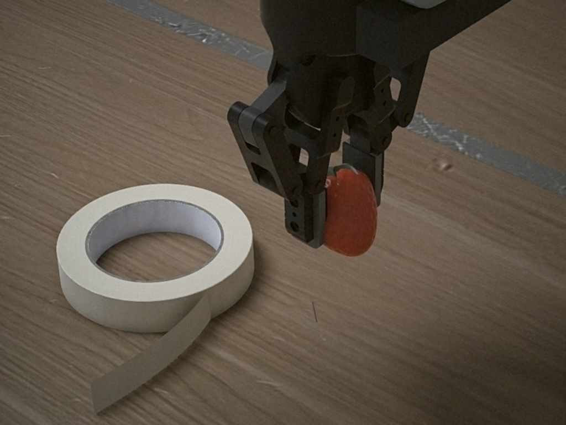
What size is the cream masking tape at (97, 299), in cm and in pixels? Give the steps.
Actual size ≈ 11.4 cm
Edge pixels: (58, 265), (253, 251)
Size in the image = √((253 − 58)² + (265 − 251)²) = 196 px
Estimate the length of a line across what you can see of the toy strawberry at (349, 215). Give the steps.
Actual size ≈ 4.9 cm
Edge pixels: (349, 256), (351, 164)
Size in the image = √((351 − 349)² + (256 − 164)²) = 92 px
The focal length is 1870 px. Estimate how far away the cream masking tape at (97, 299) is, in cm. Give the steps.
Distance from the camera = focal length × actual size ÷ size in the image = 1870 × 11.4 ÷ 196 = 108.8 cm
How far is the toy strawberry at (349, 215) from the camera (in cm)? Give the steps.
Distance from the camera = focal length × actual size ÷ size in the image = 1870 × 4.9 ÷ 92 = 99.6 cm
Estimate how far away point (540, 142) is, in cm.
122.1
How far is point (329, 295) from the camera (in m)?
1.098
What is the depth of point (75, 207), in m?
1.180
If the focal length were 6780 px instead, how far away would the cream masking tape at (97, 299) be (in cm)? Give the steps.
Distance from the camera = focal length × actual size ÷ size in the image = 6780 × 11.4 ÷ 196 = 394.3 cm
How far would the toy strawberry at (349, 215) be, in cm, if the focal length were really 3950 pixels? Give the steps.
Distance from the camera = focal length × actual size ÷ size in the image = 3950 × 4.9 ÷ 92 = 210.4 cm
